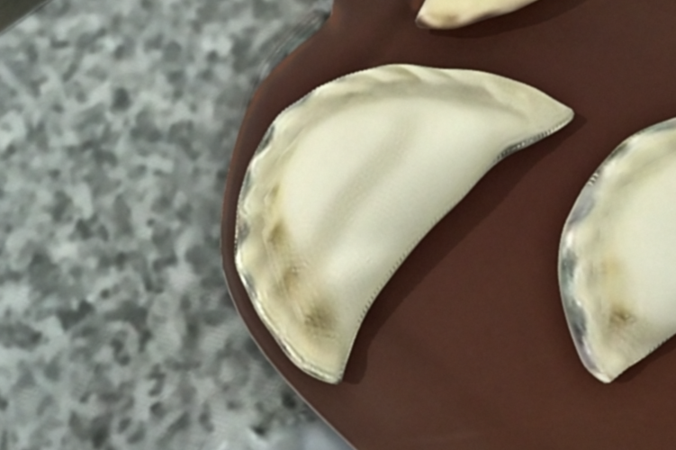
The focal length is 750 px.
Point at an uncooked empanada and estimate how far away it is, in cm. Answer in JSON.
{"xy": [328, 183], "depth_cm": 18.8}
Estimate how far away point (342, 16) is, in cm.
23.1
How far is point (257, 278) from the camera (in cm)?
19.3
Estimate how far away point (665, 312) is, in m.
0.18
